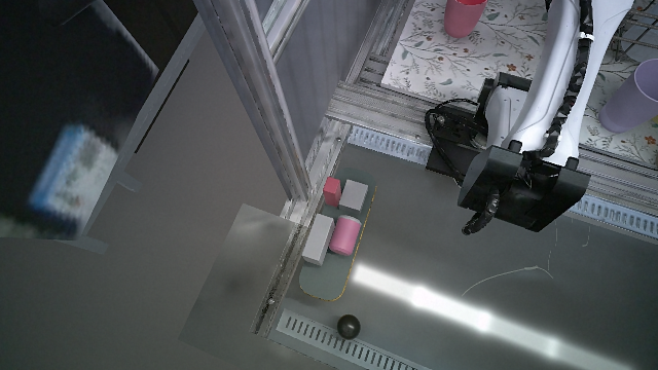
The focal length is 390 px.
Looking at this photo, what's the depth of the purple cup at (642, 103)? Answer in cm. Round it. Don't use digits.
Sixty-four centimetres.
Quick check: how far is pixel (576, 72) from the red block at (332, 199)? Answer in cm. Round it. Don't use digits.
Thirty-seven centimetres.
How far is the purple cup at (642, 103) to the light grey block at (322, 232)? Answer in cm. Round it. Don't use digits.
Fifty-seven centimetres.
Can you tell me whether pixel (239, 291) or pixel (466, 184) is closer to the camera?
Pixel (466, 184).
Camera distance of the red block at (332, 199)? Answer in cm. Round it. Don't use digits.
Sixty-three centimetres.
How far off is the light grey block at (322, 232) from whoever took this picture? Answer in cm. Round it. Don't use digits.
Sixty centimetres.
What distance is pixel (430, 46) from the camera at? Answer in cm. Round it. Don't use digits.
Eighty-four centimetres.
